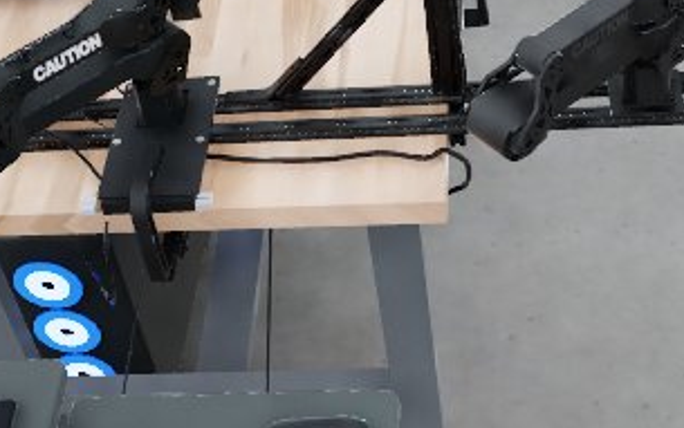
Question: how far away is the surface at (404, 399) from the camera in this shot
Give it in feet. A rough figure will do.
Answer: The depth is 7ft.

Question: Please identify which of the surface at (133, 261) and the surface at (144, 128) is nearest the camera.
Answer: The surface at (144, 128) is in front.

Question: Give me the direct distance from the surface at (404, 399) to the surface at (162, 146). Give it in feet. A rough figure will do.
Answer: Just about 2ft.

